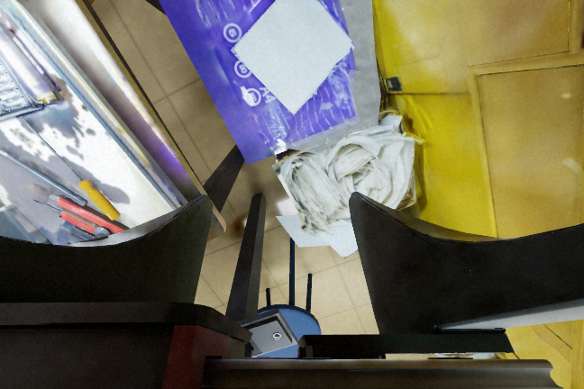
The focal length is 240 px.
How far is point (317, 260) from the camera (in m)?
1.34
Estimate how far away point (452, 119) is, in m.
0.50
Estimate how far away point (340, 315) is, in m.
1.54
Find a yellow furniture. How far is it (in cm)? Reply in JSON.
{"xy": [531, 113], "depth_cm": 31.5}
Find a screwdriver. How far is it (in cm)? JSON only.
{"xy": [86, 185], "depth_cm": 29.2}
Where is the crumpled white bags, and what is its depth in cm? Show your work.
Location: (378, 158)
Edges: (293, 204), (414, 148)
Size in pixels = √((414 − 293)² + (204 − 148)²) = 133 px
Physical size ≈ 34.1 cm
Distance = focal length × physical size / size in pixels = 240 × 34.1 / 133 = 61.5 cm
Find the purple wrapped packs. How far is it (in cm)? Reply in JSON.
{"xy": [250, 128], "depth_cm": 62.6}
